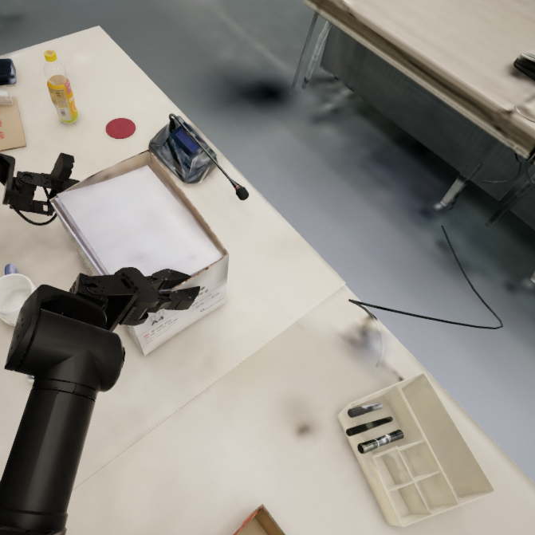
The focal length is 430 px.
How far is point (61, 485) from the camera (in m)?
0.451
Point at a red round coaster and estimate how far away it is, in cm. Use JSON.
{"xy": [116, 125], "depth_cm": 131.9}
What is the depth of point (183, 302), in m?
0.759
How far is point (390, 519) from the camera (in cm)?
79.8
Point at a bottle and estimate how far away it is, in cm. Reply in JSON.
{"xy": [62, 99], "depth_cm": 123.5}
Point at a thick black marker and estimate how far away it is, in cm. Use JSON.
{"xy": [371, 446], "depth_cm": 80.4}
